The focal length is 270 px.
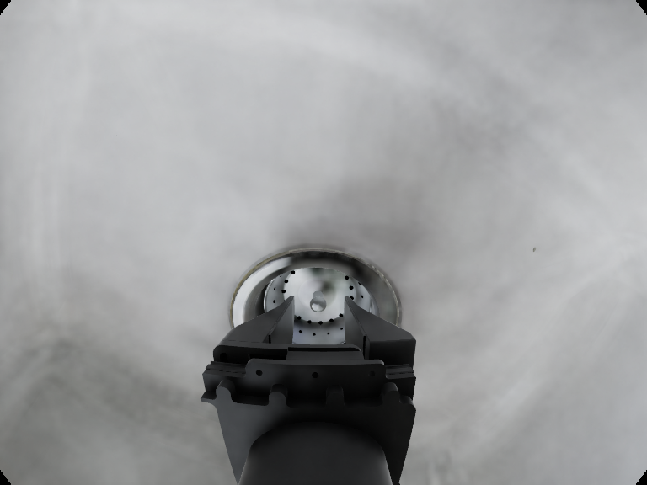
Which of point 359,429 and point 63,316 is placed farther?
point 63,316

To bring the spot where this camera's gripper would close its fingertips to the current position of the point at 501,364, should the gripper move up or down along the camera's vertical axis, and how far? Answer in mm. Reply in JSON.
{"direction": "down", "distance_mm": 67}

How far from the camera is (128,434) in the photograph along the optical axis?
0.159m

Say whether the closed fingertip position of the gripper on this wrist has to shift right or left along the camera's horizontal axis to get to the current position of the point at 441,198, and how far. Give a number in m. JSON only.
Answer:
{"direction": "right", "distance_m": 0.068}

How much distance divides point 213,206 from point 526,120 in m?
0.179

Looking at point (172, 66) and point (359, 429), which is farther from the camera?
point (172, 66)

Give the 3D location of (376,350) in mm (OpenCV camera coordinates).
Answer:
(22, 45, 105)

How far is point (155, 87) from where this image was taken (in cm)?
11.6

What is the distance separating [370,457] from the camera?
70mm

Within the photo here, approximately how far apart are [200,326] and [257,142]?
0.430 ft

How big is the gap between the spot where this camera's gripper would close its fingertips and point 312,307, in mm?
12

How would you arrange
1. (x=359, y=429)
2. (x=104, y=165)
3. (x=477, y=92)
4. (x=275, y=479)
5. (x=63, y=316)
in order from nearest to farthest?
1. (x=275, y=479)
2. (x=359, y=429)
3. (x=477, y=92)
4. (x=104, y=165)
5. (x=63, y=316)

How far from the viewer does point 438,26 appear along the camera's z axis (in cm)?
8.2

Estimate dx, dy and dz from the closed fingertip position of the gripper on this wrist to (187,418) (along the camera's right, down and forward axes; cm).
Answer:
(-12.3, 12.1, 1.0)

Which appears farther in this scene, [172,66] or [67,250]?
[67,250]

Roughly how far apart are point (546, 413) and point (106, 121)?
1.408 feet

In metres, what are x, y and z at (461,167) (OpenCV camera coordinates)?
(0.076, -0.041, 0.134)

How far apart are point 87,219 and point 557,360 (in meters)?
0.410

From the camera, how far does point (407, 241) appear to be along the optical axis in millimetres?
152

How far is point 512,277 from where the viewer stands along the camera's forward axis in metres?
0.161

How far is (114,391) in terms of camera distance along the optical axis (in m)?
0.178

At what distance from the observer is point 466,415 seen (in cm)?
21.7

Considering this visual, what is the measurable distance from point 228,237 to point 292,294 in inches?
3.04

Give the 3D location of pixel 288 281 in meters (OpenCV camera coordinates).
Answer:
(-0.026, 0.030, 0.203)

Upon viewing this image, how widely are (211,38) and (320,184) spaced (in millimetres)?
102

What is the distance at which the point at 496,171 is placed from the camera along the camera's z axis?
0.437 ft

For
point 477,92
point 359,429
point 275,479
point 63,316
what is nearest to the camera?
point 275,479
